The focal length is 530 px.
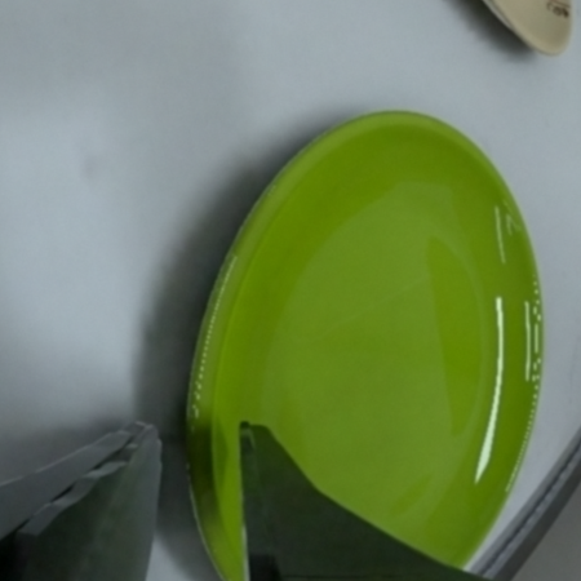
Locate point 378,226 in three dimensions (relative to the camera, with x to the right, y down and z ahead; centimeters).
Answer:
(2.4, -1.7, 14.4)

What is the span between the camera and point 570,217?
0.834 ft

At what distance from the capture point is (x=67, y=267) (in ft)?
0.313

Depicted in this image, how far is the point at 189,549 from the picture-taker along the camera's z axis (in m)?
0.115

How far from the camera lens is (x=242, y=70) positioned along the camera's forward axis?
0.392 ft

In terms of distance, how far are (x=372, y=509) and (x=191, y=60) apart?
13.0 cm

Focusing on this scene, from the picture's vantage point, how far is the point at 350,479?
0.140 meters

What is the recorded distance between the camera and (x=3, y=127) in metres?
0.085

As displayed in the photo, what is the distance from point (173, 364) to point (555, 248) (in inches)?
8.04

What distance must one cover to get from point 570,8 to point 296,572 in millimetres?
300

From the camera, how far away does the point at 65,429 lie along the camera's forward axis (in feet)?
0.315

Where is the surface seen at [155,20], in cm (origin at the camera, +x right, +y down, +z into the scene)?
(-3.0, -5.9, 10.4)

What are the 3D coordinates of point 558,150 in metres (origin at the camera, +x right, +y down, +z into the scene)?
(0.141, -0.068, 0.246)

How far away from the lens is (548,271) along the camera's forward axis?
23.3cm

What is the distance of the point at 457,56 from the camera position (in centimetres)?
18.3

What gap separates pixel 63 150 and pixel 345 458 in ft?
0.337

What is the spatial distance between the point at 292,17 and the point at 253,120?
3.4cm
